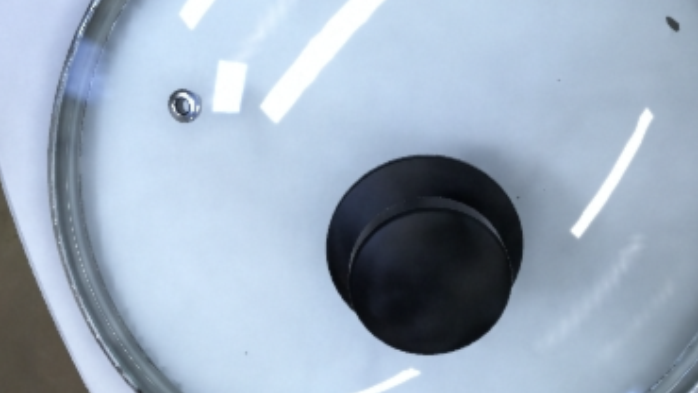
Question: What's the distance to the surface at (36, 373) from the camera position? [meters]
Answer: 1.132 meters

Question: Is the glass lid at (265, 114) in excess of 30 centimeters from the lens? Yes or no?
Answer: no

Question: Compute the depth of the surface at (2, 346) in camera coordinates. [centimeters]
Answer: 111.6 centimeters

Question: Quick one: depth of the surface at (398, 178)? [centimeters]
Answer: 17.2 centimeters

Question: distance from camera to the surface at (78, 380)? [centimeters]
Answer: 113.3 centimeters

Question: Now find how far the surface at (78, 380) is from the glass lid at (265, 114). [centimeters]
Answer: 112.4 centimeters

